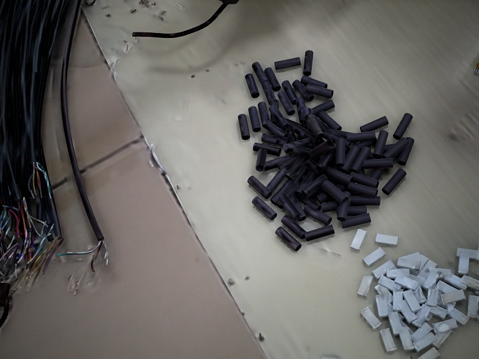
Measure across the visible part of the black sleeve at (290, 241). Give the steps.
Physical size ≈ 2.1 cm
Edge pixels: (276, 228), (299, 249)
Size in the image = √((299 − 276)² + (249 − 228)²) = 31 px
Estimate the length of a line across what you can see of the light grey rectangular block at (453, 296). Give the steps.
Physical size ≈ 1.5 cm
Edge pixels: (441, 300), (464, 294)
Size in the image = √((464 − 441)² + (300 − 294)²) = 24 px
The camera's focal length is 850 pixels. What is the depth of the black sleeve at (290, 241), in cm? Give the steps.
Distance from the camera = focal length × physical size / size in the image = 850 × 2.1 / 31 = 57.6 cm
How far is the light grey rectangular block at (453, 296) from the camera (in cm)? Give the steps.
Distance from the camera = focal length × physical size / size in the image = 850 × 1.5 / 24 = 53.1 cm
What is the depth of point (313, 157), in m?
0.603
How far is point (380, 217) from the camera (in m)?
0.586
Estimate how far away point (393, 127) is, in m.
0.619
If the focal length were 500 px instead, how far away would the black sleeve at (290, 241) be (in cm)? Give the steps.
Distance from the camera = focal length × physical size / size in the image = 500 × 2.1 / 31 = 33.9 cm
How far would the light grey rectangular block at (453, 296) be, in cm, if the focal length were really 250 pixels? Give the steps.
Distance from the camera = focal length × physical size / size in the image = 250 × 1.5 / 24 = 15.6 cm
